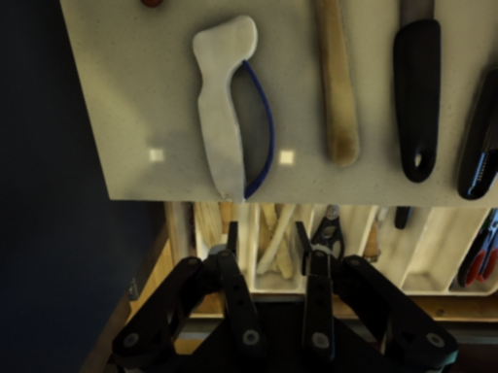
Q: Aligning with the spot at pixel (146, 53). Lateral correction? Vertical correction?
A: left: 9.3 cm, then up: 13.1 cm
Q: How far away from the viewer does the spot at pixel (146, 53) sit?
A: 18.1 cm
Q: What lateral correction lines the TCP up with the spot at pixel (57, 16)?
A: left: 14.9 cm
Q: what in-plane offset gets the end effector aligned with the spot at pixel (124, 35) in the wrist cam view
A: left: 10.7 cm, then up: 14.4 cm
